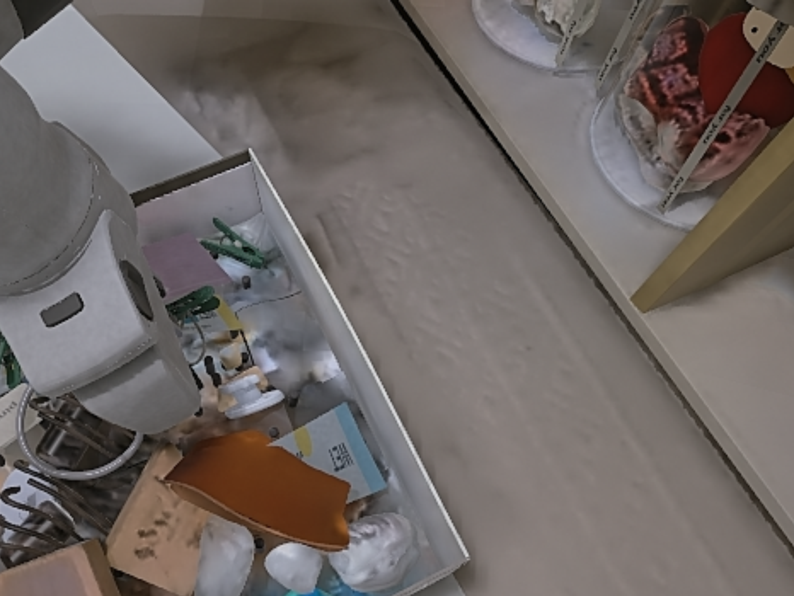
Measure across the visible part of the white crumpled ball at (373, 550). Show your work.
True span ≈ 4.5 cm
Edges: (365, 517), (383, 589)
Span in the image = sqrt((383 - 365)^2 + (589 - 517)^2) = 74 px
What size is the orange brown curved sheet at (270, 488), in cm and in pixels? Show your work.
True span ≈ 10.9 cm
Edges: (190, 451), (345, 523)
Span in the image = sqrt((345 - 190)^2 + (523 - 451)^2) = 171 px
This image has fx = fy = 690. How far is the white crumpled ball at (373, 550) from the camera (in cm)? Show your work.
Depth = focal length * true span / span in the image = 690 * 4.5 / 74 = 42.0 cm
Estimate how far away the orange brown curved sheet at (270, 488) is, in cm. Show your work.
Depth = focal length * true span / span in the image = 690 * 10.9 / 171 = 44.0 cm
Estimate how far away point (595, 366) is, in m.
0.563
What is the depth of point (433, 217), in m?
0.628
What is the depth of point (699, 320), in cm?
55.4
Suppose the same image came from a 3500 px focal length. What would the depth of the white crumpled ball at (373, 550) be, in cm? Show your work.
Depth = focal length * true span / span in the image = 3500 * 4.5 / 74 = 212.8 cm
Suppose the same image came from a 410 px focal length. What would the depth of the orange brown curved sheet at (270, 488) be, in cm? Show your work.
Depth = focal length * true span / span in the image = 410 * 10.9 / 171 = 26.1 cm
